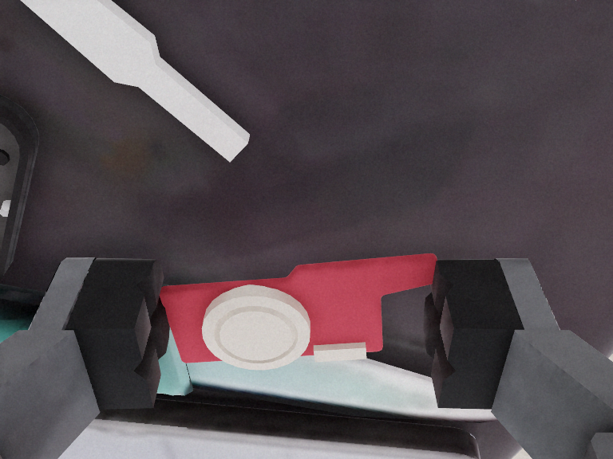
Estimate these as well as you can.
Query: Do we move right or left to line up with the white pry strip?
Result: left
Query: what's the forward distance to the white pry strip from the fingertips along the approach axis
(in centimetres) Just the number.
Result: 1.6
